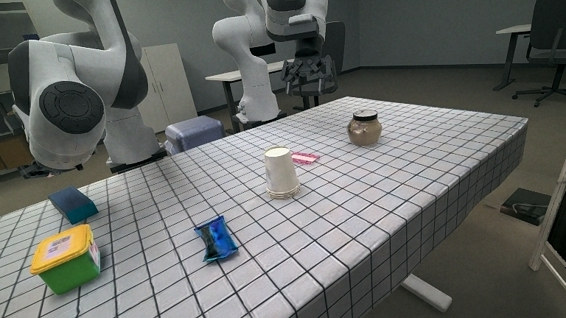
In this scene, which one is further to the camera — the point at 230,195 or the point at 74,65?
the point at 230,195

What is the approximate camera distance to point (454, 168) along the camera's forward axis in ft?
1.80

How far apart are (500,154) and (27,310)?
972mm

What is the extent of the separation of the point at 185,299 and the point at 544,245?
1.37 m

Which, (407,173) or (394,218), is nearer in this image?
(394,218)

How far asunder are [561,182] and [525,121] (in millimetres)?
439

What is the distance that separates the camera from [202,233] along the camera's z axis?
44.9cm

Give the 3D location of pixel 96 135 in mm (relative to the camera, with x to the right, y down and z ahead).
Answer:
(-277, -36, 385)

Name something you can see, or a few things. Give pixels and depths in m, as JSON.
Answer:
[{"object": "green container", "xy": [57, 282], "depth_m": 0.378}, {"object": "blue packet", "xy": [219, 234], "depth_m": 0.432}, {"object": "blue box", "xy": [87, 212], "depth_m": 0.578}, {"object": "brown jar", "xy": [363, 135], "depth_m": 0.689}]

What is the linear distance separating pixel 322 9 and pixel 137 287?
77.1 cm

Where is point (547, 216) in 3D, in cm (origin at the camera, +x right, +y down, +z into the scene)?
(102.3, 22.4, 100.1)

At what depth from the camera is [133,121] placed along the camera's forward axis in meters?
0.81

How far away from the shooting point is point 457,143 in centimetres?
65.0

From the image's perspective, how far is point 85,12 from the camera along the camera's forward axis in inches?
25.62

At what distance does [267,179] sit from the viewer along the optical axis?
1.753ft

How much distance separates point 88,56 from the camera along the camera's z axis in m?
0.41

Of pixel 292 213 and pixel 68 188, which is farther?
pixel 68 188

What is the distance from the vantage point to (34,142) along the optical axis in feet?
1.31
